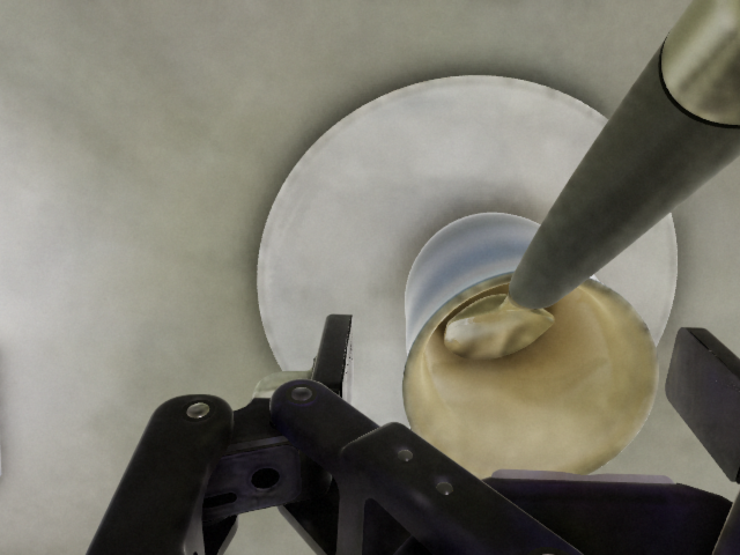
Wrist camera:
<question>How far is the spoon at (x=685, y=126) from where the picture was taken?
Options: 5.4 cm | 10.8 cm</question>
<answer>5.4 cm</answer>
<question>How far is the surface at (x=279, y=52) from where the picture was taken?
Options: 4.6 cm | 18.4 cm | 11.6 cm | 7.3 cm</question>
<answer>18.4 cm</answer>
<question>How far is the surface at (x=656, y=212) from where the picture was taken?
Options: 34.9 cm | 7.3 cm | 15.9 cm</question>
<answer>7.3 cm</answer>
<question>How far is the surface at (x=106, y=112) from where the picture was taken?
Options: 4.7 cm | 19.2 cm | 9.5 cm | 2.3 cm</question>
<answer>19.2 cm</answer>
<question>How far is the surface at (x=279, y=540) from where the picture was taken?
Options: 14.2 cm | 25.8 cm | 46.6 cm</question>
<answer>25.8 cm</answer>
